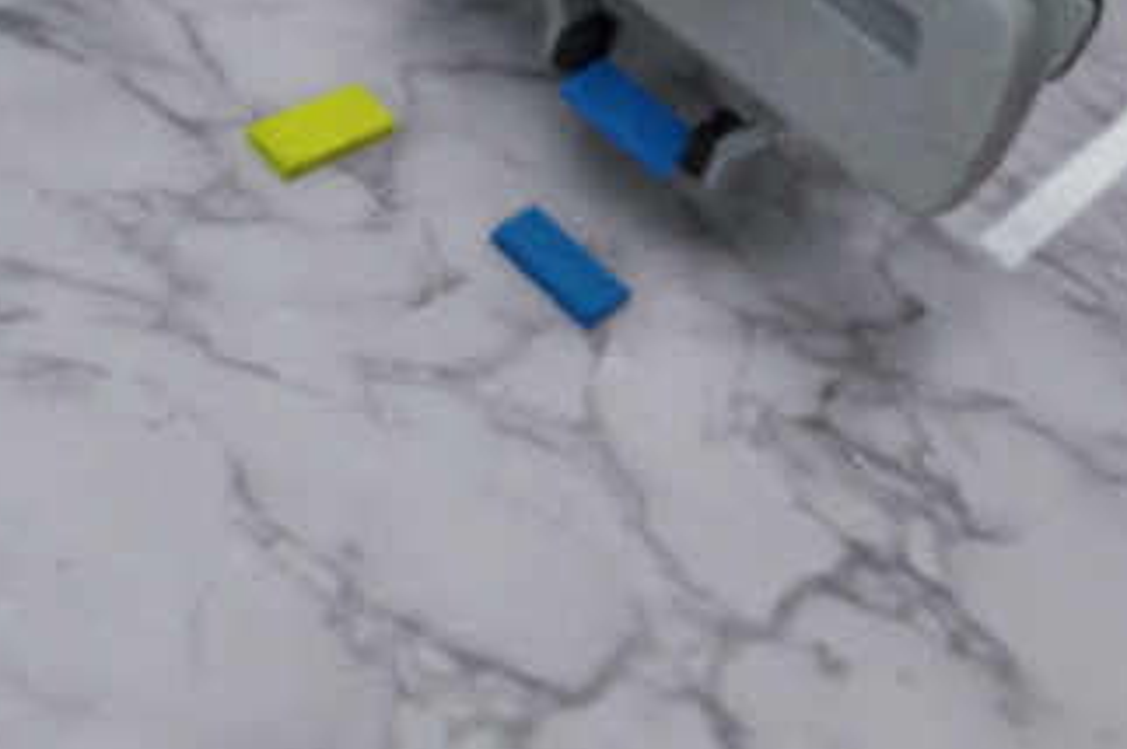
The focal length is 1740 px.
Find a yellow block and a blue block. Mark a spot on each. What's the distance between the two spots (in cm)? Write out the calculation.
Yellow block: pixel (306, 131), depth: about 52.9 cm
Blue block: pixel (610, 110), depth: about 52.3 cm
Gap across the image: about 9.3 cm
Depth gap = 52.9 - 52.3 = 0.6 cm
Straight-line distance = sqrt(gap across the image^2 + depth gap^2) = sqrt(9.3^2 + 0.6^2) = 9.3 cm
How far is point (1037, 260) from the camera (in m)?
0.642
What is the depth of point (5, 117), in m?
0.496
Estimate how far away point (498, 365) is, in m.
0.510
